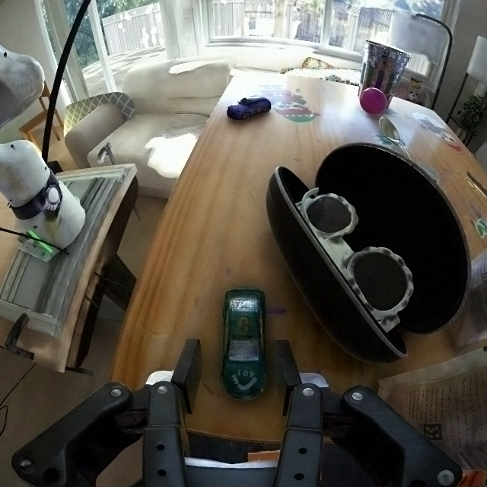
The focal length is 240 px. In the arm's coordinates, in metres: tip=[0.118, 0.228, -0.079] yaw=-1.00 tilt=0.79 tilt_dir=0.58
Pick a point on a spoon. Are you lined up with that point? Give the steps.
Spoon: pixel (388, 130)
Where the gripper would land if it went straight down: (237, 353)
Gap right in the image ~ 0.228 m
Gap up in the image ~ 0.294 m
Image right, in the arm's axes = (cos(yaw), sin(yaw)) = (cos(-1.00), sin(-1.00)) = (0.540, -0.841)
Image up, in the arm's axes = (-sin(yaw), cos(yaw)) = (0.841, 0.540)
Move = gap right * image right + gap up * image up = 0.228 * (0.540, -0.841) + 0.294 * (0.841, 0.540) = (0.370, -0.033) m
Goal = tip + move = (0.118, 0.228) + (0.370, -0.033) = (0.488, 0.195) m
Length of the move = sqrt(0.370**2 + (-0.033)**2) = 0.371 m
Lined up (within 0.02 m)? 0.371 >= 0.02, so no
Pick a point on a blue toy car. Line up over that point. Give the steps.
Blue toy car: pixel (257, 106)
Where the gripper would land if it went straight down: (237, 353)
Gap right in the image ~ 0.023 m
Gap up in the image ~ 0.307 m
Image right, in the arm's axes = (cos(yaw), sin(yaw)) = (cos(-1.00), sin(-1.00)) = (0.540, -0.841)
Image up, in the arm's axes = (-sin(yaw), cos(yaw)) = (0.841, 0.540)
Move = gap right * image right + gap up * image up = 0.023 * (0.540, -0.841) + 0.307 * (0.841, 0.540) = (0.271, 0.146) m
Goal = tip + move = (0.118, 0.228) + (0.271, 0.146) = (0.389, 0.374) m
Length of the move = sqrt(0.271**2 + 0.146**2) = 0.308 m
Lined up already (within 0.02 m)? 0.308 >= 0.02, so no
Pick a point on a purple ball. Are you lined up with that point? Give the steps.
Purple ball: pixel (372, 97)
Where the gripper would land if it went straight down: (237, 353)
Gap right in the image ~ 0.213 m
Gap up in the image ~ 0.348 m
Image right, in the arm's axes = (cos(yaw), sin(yaw)) = (cos(-1.00), sin(-1.00)) = (0.540, -0.841)
Image up, in the arm's axes = (-sin(yaw), cos(yaw)) = (0.841, 0.540)
Move = gap right * image right + gap up * image up = 0.213 * (0.540, -0.841) + 0.348 * (0.841, 0.540) = (0.408, 0.009) m
Goal = tip + move = (0.118, 0.228) + (0.408, 0.009) = (0.526, 0.237) m
Length of the move = sqrt(0.408**2 + 0.009**2) = 0.408 m
Lined up (within 0.02 m)? 0.408 >= 0.02, so no
